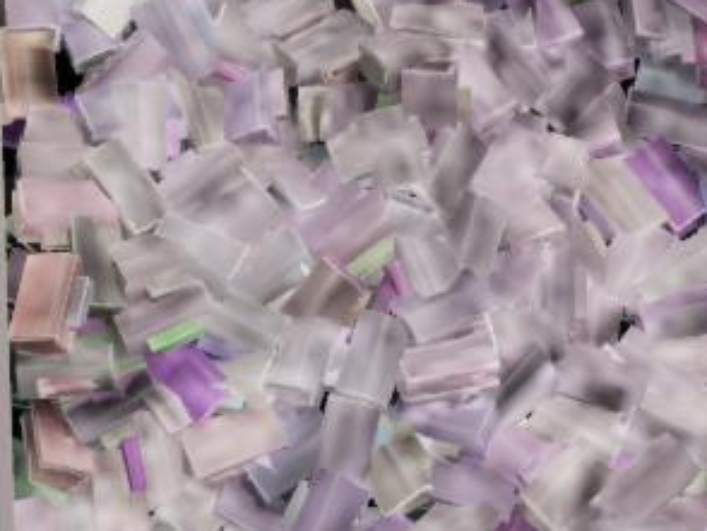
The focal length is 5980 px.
Estimate how far from the lens point <684, 450> is. Answer in cm. Just the number.
58.1
How far is point <68, 428> from me, looking through this camera? Answer in cm. Just the number.
57.8
How far from point <68, 428> is point <164, 255>? Answer in cm. Just the number.
1.9
Along the viewing direction, how far away is point <58, 294>? Answer in cm. Just the number.
57.4
